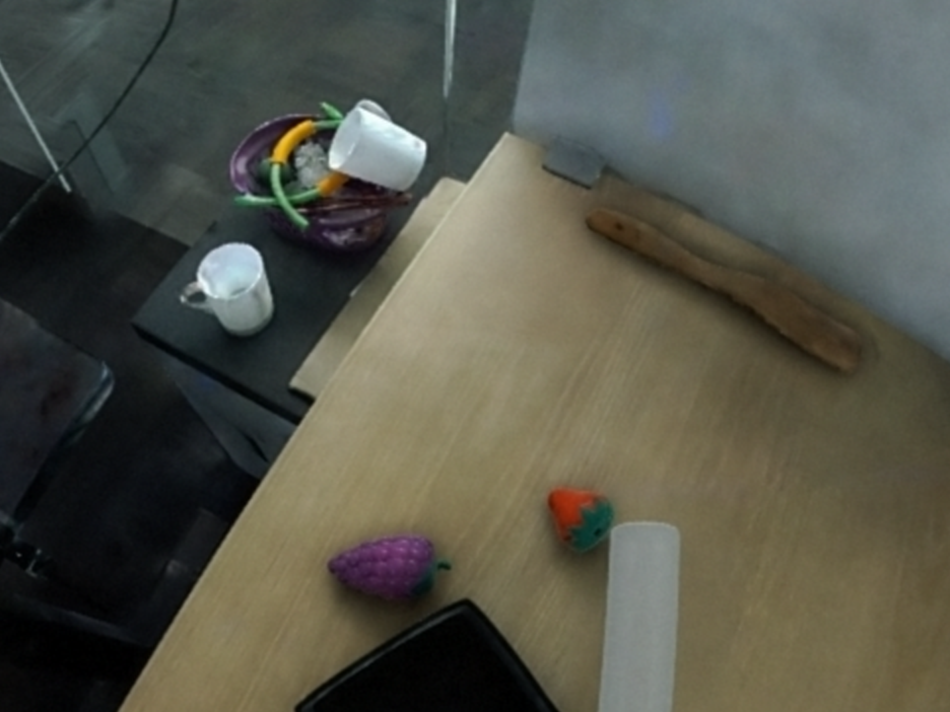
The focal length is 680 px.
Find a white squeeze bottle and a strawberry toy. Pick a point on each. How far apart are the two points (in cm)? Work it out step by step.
White squeeze bottle: pixel (631, 618), depth: about 42.7 cm
Strawberry toy: pixel (578, 525), depth: about 46.0 cm
Gap across the image: about 6.7 cm
Depth gap = 46.0 - 42.7 = 3.3 cm
Distance = sqrt(gap across the image^2 + depth gap^2) = sqrt(6.7^2 + 3.3^2) = 7.5 cm
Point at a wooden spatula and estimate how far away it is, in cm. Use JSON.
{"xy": [824, 334], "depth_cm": 56.0}
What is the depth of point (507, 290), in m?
0.583
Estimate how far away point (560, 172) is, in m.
0.638
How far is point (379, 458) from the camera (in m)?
0.522
